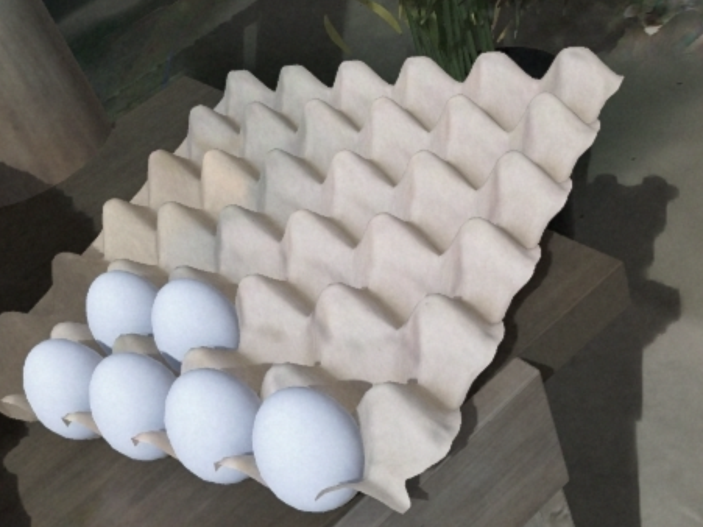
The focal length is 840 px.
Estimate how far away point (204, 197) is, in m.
0.50
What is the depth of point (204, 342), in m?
0.38
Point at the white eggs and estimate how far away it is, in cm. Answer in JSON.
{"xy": [301, 435], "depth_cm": 29.8}
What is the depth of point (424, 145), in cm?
47.0
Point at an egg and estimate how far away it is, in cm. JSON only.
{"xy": [175, 312], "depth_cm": 37.8}
